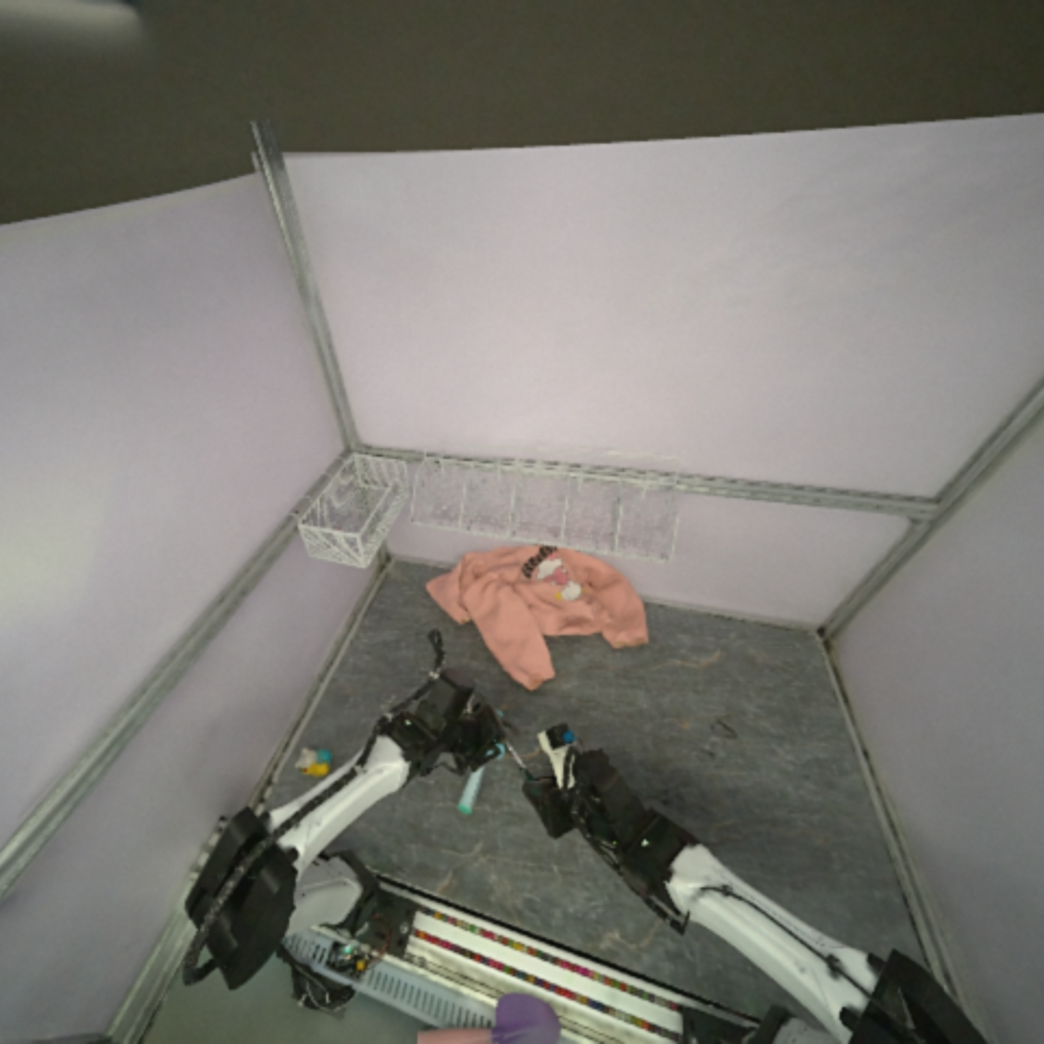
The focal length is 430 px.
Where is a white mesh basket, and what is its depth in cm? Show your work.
Location: (333, 488)
Edges: (322, 558), (381, 457)
Apparent span = √((381 - 322)² + (558 - 457)²) = 117 px
Physical span ≈ 28.5 cm
Distance = focal length × physical span / apparent span = 430 × 28.5 / 117 = 104.7 cm
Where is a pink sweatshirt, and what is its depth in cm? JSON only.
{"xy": [568, 579], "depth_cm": 109.2}
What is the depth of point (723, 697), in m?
0.941
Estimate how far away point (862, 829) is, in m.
0.755
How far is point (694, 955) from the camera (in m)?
0.658
